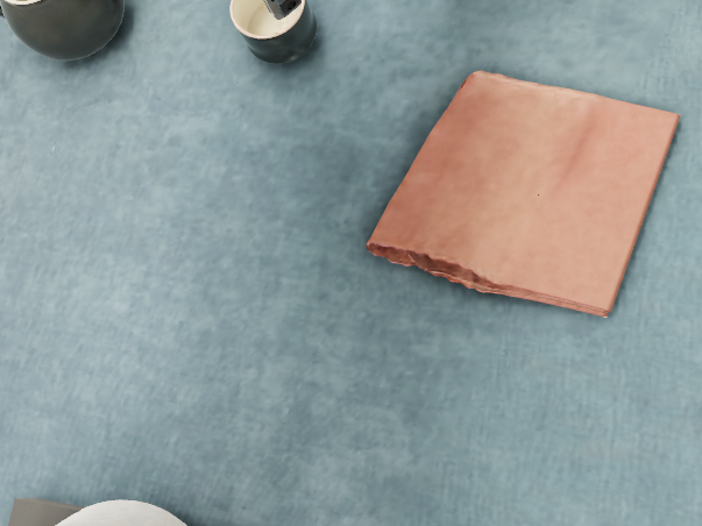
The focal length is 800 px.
The point at 204,82 — depth (millimetres)? Format: JSON
Answer: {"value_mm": 625}
Camera-to-folded salmon-red cloth seen at 589,179 range (millimetres)? Format: JSON
Answer: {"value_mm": 537}
distance from camera to the point at 274,319 (millimetres)? Format: JSON
Answer: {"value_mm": 563}
what is distance of the point at 667,84 to the camera
Report lengths in millimetres. Format: JSON
Answer: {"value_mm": 552}
Judge whether the point at 213,232 lies more than 1400 mm away from the camera. Format: JSON
Answer: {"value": false}
